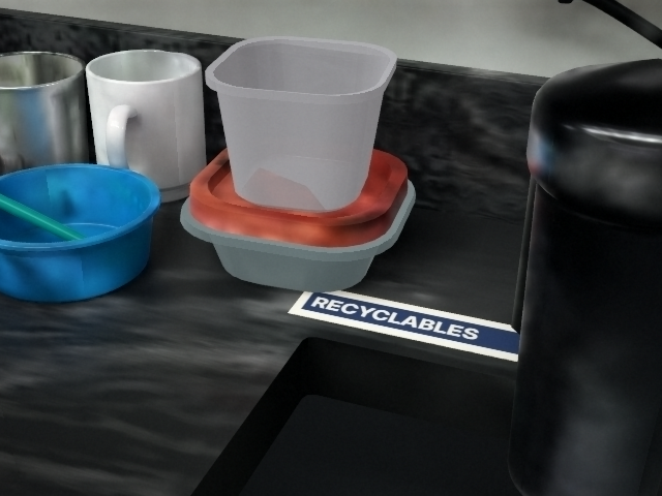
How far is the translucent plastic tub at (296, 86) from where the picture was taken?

60.1 centimetres

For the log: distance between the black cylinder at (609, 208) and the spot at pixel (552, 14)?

31.4 centimetres

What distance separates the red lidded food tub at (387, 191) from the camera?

55.7 centimetres

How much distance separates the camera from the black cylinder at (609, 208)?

31.5 centimetres

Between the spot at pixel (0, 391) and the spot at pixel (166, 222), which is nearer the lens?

the spot at pixel (0, 391)

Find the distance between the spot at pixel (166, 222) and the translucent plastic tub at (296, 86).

13.3 centimetres

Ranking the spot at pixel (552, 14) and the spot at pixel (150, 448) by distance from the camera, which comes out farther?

the spot at pixel (552, 14)

